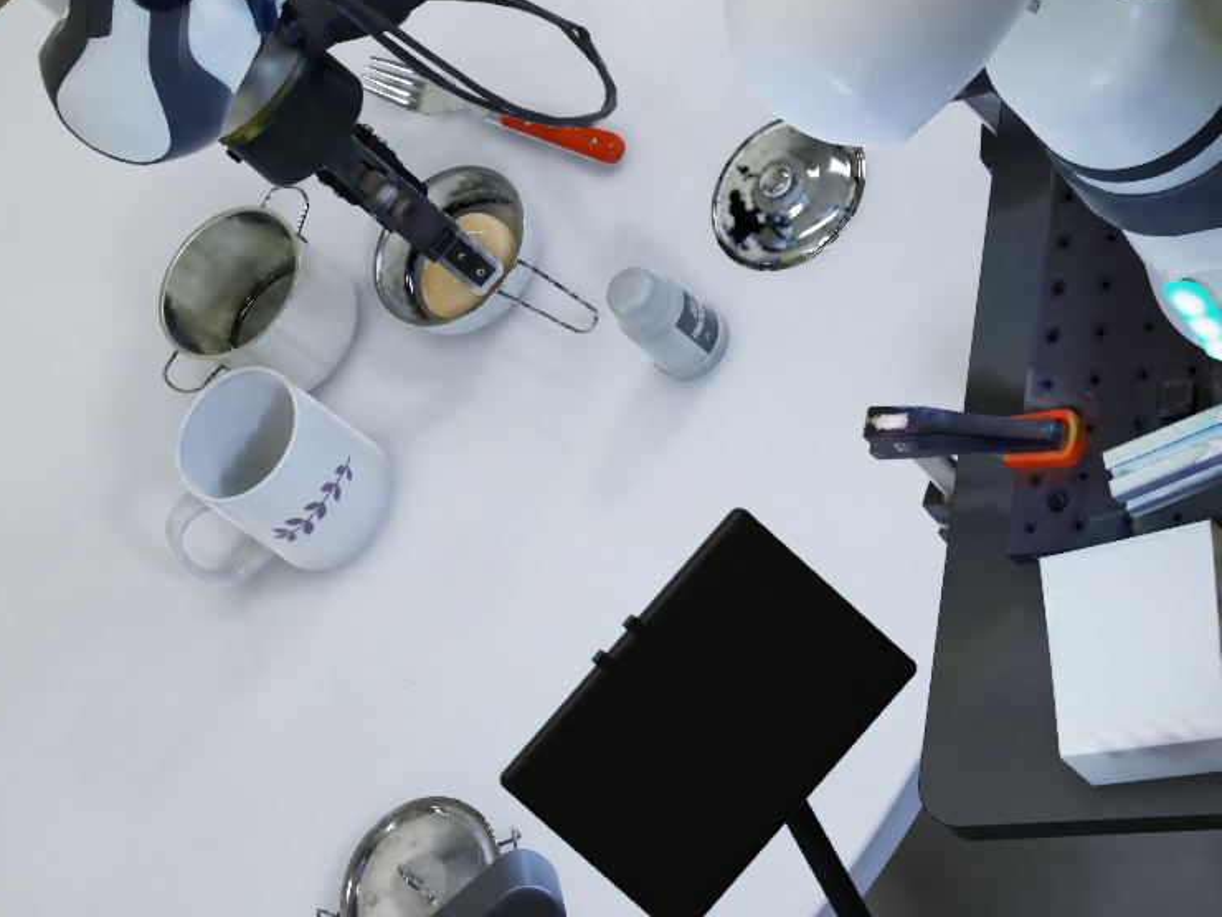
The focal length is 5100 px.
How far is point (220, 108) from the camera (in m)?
2.58
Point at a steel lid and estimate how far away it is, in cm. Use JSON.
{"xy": [790, 197], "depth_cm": 275.1}
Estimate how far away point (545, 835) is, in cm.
268.0
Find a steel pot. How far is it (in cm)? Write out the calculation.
Position in the image: (210, 285)
Endpoints: (160, 290), (353, 287)
Size in the image = sqrt((353 - 160)^2 + (290 - 287)^2) = 193 px
True size ≈ 11.0 cm
Distance = focal length * true size / size in the image = 5100 * 11.0 / 193 = 290.7 cm
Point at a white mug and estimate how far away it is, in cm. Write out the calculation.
Position in the image: (250, 420)
Endpoints: (200, 581), (327, 409)
Size in the image = sqrt((327 - 200)^2 + (581 - 409)^2) = 214 px
True size ≈ 12.4 cm
Distance = focal length * true size / size in the image = 5100 * 12.4 / 214 = 295.5 cm
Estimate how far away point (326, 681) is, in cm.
280.4
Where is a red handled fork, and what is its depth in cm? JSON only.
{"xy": [595, 146], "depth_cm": 283.7}
